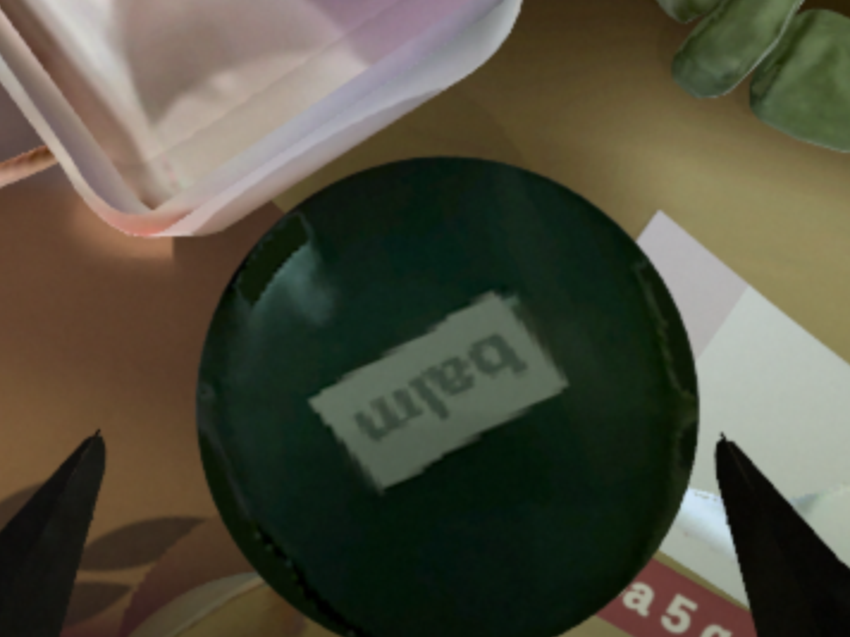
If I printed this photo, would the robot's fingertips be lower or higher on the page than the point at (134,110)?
lower

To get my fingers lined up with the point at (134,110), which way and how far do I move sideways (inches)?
left: 2.1

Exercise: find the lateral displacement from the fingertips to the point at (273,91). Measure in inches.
left: 1.0

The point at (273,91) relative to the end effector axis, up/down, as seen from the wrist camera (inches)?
up: 1.6

